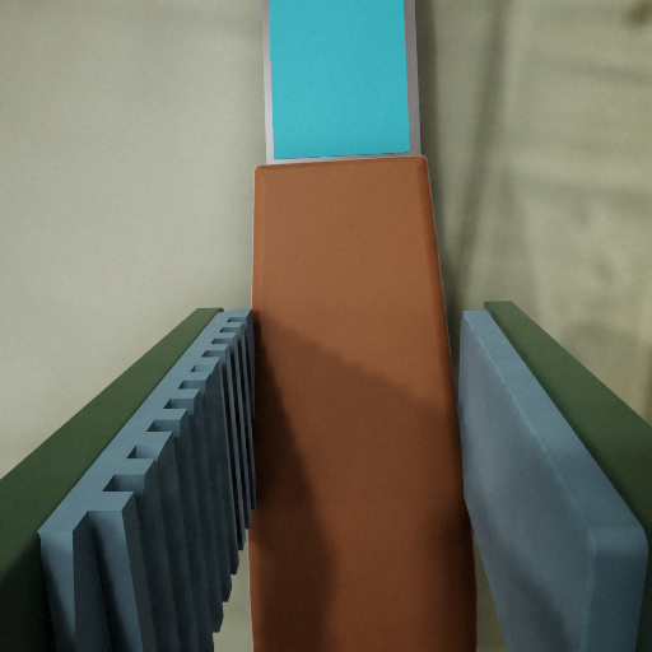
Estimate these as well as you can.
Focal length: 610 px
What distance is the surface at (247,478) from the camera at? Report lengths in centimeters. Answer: 7.3 cm
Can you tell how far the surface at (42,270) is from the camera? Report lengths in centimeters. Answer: 10.9 cm
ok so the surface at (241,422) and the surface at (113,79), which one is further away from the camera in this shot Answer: the surface at (113,79)
